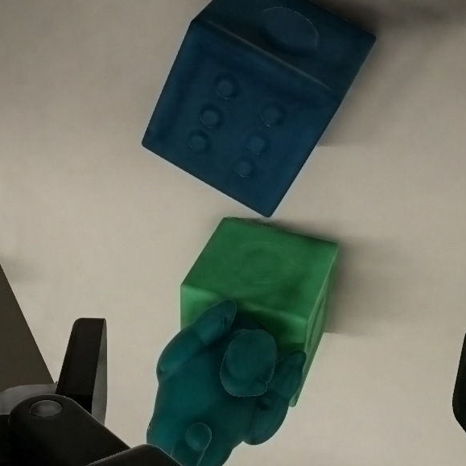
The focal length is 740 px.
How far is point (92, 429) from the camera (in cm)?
11.1
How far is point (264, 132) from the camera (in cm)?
24.9
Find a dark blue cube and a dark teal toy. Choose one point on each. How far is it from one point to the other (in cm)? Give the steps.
Dark blue cube: at (285, 54), depth ~ 24.0 cm
Dark teal toy: at (199, 397), depth ~ 27.7 cm
Gap in the image plane ~ 11.9 cm
Depth gap = 27.7 - 24.0 = 3.7 cm
Total distance = sqrt(gap in the image plane**2 + depth gap**2) = sqrt(11.9**2 + 3.7**2) = 12.5 cm
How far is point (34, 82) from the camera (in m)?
0.347
